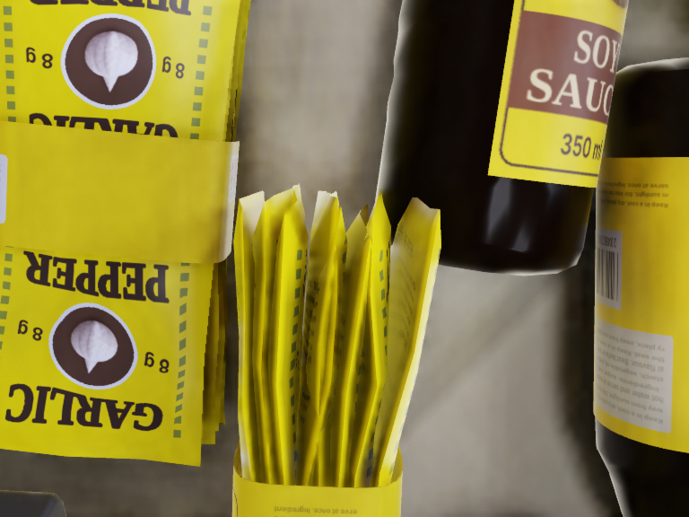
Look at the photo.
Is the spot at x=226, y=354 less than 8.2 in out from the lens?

no

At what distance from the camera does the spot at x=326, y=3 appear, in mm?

The camera is 247 mm from the spot at x=326, y=3.

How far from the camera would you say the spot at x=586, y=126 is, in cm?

20.1 cm from the camera.

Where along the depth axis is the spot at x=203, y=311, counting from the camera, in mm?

Maybe 224 mm.

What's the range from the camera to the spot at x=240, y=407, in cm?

16.5 cm from the camera.

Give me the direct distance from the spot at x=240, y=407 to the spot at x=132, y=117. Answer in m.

Close to 0.091 m.

